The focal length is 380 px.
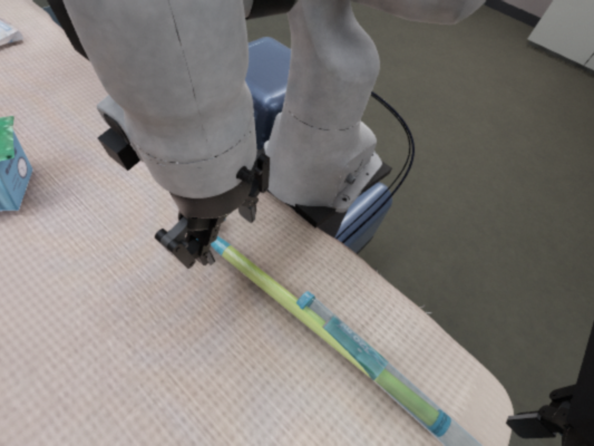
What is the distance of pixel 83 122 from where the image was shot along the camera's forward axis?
2.036 ft

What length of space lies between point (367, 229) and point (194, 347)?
0.767m

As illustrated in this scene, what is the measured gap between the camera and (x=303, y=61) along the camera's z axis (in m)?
0.437

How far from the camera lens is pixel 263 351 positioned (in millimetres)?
445

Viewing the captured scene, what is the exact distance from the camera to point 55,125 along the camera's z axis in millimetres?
604

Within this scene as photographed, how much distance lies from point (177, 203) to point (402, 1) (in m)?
0.282

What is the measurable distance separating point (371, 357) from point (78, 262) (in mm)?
379

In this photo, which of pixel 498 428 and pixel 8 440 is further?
pixel 498 428

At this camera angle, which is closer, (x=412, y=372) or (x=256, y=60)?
(x=412, y=372)

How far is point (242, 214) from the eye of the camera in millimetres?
459

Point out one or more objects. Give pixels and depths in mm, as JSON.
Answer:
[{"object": "small blue box", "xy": [2, 195], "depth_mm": 466}]

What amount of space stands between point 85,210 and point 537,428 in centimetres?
58.3

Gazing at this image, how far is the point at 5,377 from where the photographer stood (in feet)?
1.231

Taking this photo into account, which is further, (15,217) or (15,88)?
(15,88)

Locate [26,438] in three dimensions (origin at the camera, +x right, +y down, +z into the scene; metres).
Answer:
(-0.260, 0.207, 0.348)

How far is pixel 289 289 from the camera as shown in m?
0.502

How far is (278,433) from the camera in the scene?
1.298 ft

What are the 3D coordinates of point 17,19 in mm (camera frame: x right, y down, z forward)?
(-592, -430, 769)
